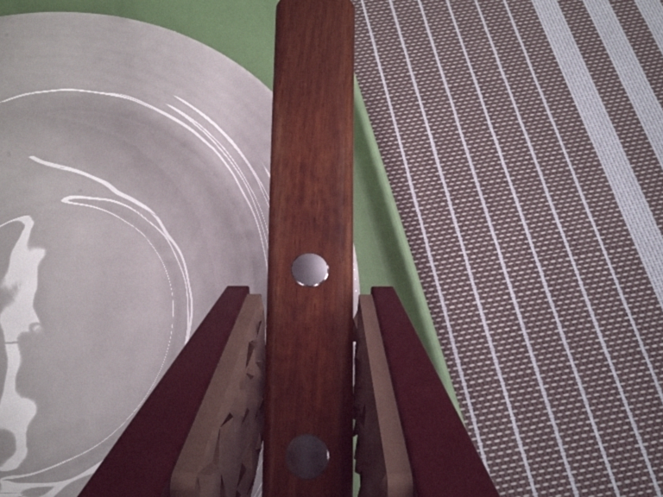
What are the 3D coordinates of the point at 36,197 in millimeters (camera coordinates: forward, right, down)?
(180, -110, -19)

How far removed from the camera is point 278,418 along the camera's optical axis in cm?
6.9

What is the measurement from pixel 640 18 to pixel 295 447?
248mm

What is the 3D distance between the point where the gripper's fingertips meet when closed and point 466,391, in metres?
0.104

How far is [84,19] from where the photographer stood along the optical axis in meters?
0.171

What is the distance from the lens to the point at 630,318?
17.2 centimetres

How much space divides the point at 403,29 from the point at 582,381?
0.533ft

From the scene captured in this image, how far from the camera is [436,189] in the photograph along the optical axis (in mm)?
191

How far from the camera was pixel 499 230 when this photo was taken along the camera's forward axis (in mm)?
184

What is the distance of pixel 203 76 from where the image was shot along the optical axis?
163 mm

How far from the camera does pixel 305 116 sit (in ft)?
0.291

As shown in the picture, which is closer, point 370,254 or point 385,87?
point 370,254

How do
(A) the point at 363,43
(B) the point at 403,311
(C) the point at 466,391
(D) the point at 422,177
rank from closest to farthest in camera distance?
1. (B) the point at 403,311
2. (C) the point at 466,391
3. (D) the point at 422,177
4. (A) the point at 363,43

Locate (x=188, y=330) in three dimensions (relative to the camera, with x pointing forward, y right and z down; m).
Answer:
(0.161, -0.048, 0.027)

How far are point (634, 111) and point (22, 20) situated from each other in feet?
0.784

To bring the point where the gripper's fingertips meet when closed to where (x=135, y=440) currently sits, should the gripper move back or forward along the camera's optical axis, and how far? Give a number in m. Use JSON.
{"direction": "back", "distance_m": 0.037}

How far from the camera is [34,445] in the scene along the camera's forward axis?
0.495 feet

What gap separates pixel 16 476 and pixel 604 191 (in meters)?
0.227

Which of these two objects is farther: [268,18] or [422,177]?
[268,18]

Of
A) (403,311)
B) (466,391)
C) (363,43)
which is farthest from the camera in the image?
(363,43)

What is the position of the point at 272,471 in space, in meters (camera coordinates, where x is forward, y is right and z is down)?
(0.066, -0.008, 0.031)

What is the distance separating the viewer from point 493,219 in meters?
0.186

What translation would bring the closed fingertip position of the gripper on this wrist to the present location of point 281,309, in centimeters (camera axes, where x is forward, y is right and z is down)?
(-0.3, -0.4, -0.8)

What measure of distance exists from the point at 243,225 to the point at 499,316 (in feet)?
0.313

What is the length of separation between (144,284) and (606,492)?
6.52 inches

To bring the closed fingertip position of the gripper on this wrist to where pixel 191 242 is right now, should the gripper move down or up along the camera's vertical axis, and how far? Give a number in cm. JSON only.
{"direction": "up", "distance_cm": 2.0}

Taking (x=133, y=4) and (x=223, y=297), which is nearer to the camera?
(x=223, y=297)
